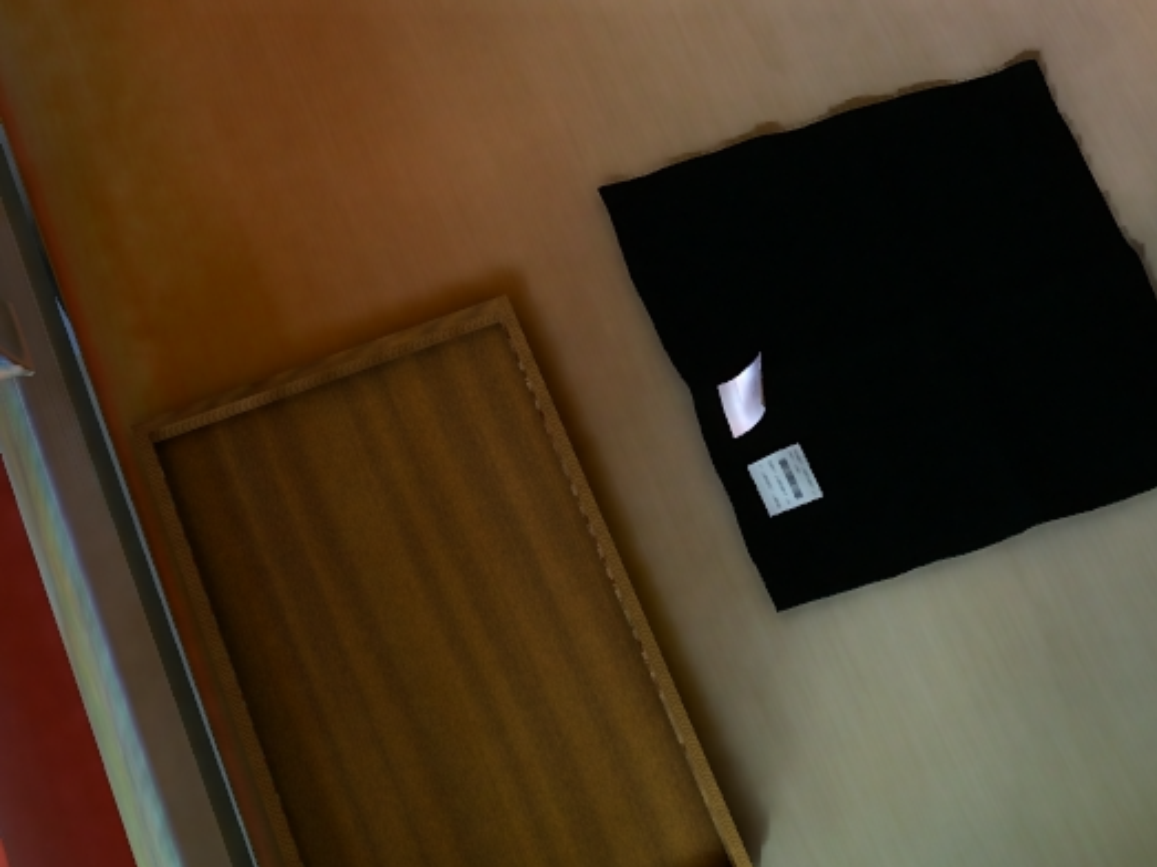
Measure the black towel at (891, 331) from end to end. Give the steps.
Physical span ≈ 30.7 cm
Edges: (694, 406), (1127, 243)
Span in pixels = √((1127 − 694)² + (406 − 243)²) = 463 px
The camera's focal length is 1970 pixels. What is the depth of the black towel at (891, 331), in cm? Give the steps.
Depth = focal length × physical span / span in pixels = 1970 × 30.7 / 463 = 130.6 cm
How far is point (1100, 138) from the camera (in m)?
1.313
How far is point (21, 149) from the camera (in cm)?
126.6
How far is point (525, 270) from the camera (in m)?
1.256
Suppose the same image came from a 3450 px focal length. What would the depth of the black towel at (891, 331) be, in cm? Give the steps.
Depth = focal length × physical span / span in pixels = 3450 × 30.7 / 463 = 228.8 cm
